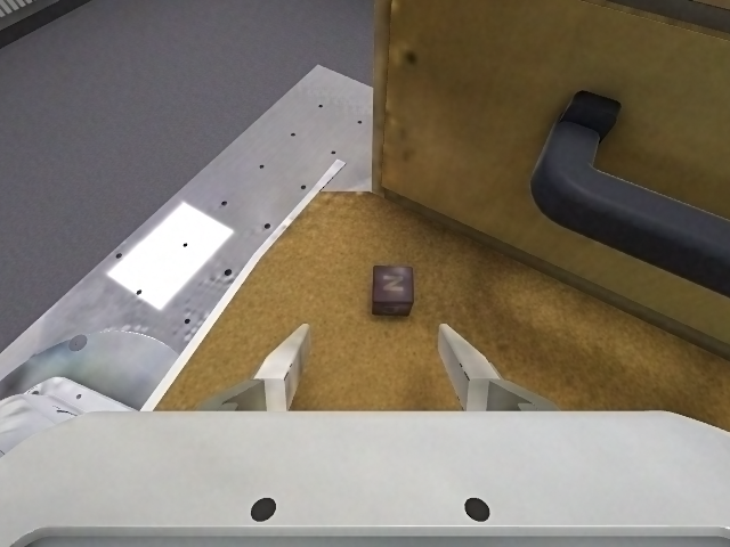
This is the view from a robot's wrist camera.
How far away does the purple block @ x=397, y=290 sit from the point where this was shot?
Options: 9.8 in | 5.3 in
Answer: 9.8 in
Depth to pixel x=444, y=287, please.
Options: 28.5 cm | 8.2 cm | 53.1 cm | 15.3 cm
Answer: 28.5 cm
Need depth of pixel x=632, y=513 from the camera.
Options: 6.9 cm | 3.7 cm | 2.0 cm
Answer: 6.9 cm
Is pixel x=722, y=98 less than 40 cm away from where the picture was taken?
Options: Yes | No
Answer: Yes
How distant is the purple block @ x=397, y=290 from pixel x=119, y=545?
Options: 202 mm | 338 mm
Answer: 202 mm
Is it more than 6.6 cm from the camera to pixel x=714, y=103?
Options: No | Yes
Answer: Yes
